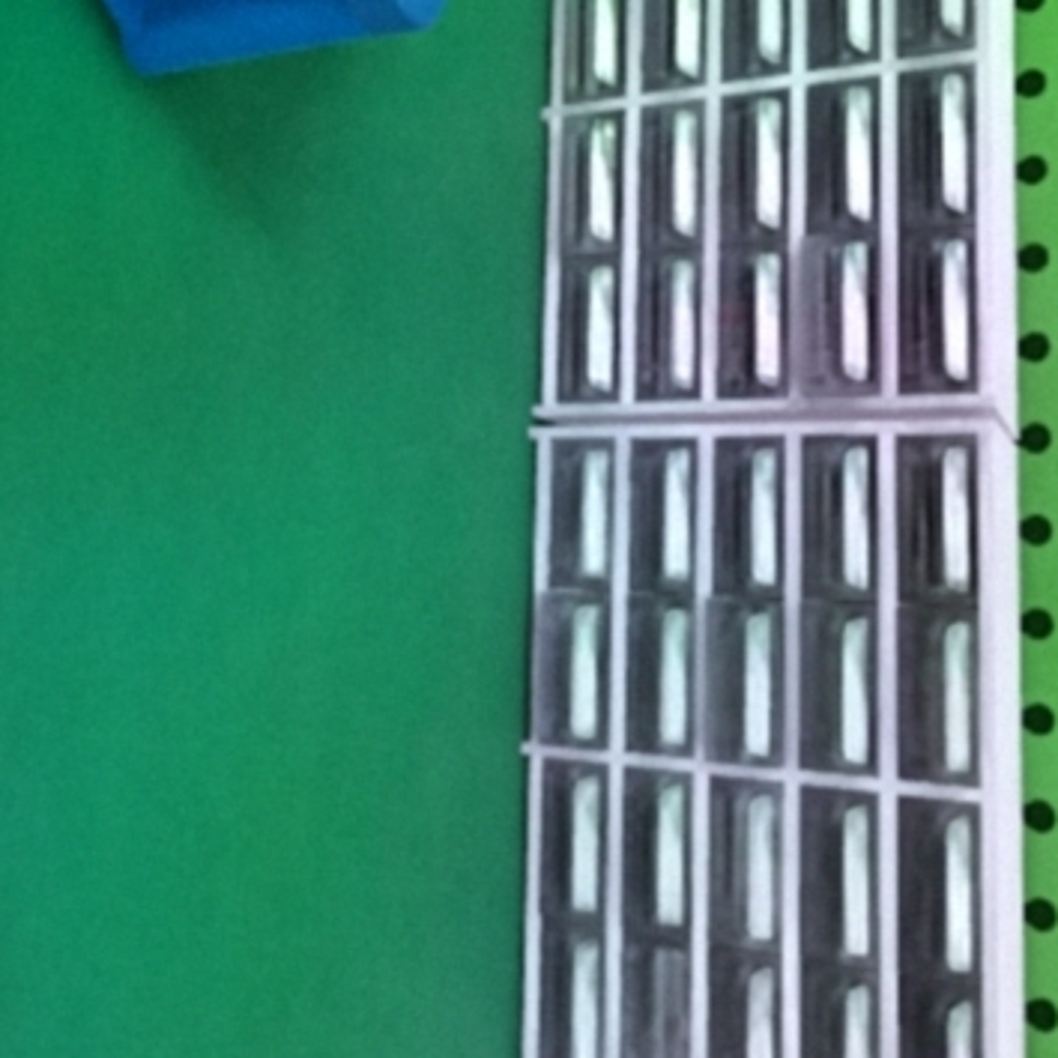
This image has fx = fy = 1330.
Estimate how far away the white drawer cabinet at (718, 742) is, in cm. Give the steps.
Actual size ≈ 22.8 cm
Opposite edges: (523, 742), (1018, 742)
Apparent size = 1018 - 523 = 495 px
Distance = focal length · actual size / apparent size = 1330 · 22.8 / 495 = 61.3 cm
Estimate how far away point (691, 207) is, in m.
0.669
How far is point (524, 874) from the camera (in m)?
0.676
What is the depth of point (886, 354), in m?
0.618
